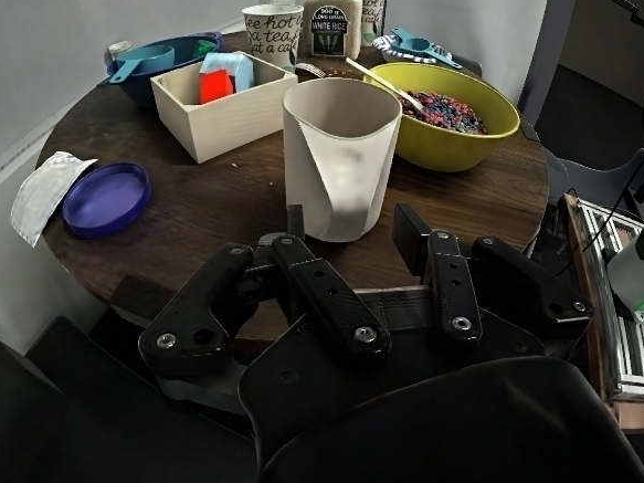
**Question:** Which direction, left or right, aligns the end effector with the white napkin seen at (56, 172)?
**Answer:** Left

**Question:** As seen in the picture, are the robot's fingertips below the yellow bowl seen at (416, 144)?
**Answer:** Yes

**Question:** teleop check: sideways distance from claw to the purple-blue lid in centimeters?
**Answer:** 21.1 centimeters to the left

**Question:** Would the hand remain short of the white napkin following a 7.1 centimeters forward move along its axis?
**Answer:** Yes

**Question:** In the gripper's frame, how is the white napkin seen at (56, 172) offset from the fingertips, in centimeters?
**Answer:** 30.7 centimeters to the left; 1.2 centimeters down; 16.0 centimeters forward

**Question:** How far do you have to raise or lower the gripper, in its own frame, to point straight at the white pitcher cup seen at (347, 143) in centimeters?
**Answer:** 3.4 centimeters up

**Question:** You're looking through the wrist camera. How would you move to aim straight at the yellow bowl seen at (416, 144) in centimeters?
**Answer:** 8.7 centimeters to the right; 1.4 centimeters up

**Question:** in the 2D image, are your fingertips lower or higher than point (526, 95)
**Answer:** Lower

